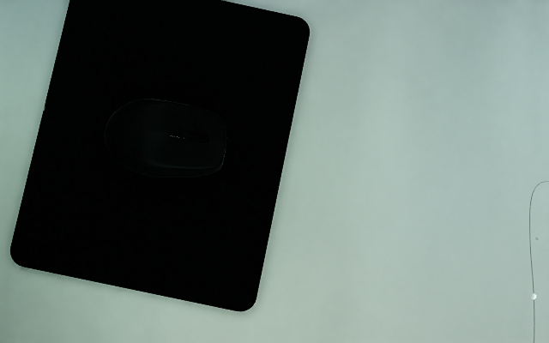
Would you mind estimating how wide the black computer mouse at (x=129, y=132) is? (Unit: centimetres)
~6 centimeters
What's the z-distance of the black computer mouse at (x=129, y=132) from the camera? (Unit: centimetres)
~126 centimeters
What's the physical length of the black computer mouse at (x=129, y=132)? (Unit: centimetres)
~10 centimeters
